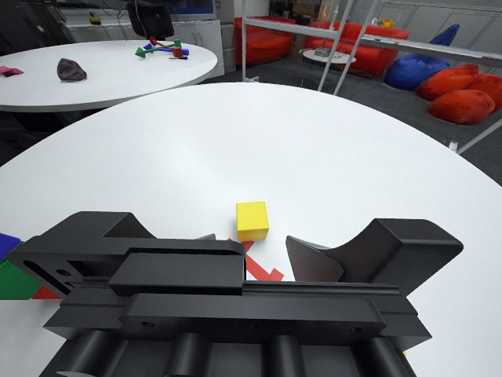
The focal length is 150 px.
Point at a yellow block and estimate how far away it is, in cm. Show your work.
Position in the image: (249, 224)
Endpoints: (251, 201), (253, 240)
Apparent size = sqrt((253 - 251)**2 + (240 - 201)**2) = 39 px
Real size ~ 6.5 cm
Depth = focal length * real size / apparent size = 150 * 6.5 / 39 = 25.0 cm
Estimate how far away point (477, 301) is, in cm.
22.1
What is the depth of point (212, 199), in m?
0.314
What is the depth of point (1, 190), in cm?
31.1
